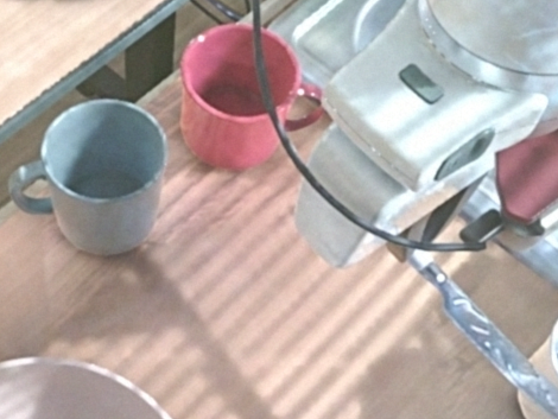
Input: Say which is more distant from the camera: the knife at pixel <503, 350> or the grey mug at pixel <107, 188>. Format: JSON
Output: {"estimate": "grey mug"}
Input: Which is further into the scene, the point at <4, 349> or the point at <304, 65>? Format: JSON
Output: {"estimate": "point at <304, 65>"}
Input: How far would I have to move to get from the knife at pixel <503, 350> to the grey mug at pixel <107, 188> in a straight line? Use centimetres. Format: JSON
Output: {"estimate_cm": 32.1}
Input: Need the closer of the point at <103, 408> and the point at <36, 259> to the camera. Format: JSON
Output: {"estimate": "point at <103, 408>"}
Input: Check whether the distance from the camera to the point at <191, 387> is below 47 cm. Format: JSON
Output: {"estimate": false}
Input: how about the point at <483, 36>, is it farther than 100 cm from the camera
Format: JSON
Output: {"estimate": false}
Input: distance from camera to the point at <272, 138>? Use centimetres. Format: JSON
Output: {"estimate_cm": 76.5}
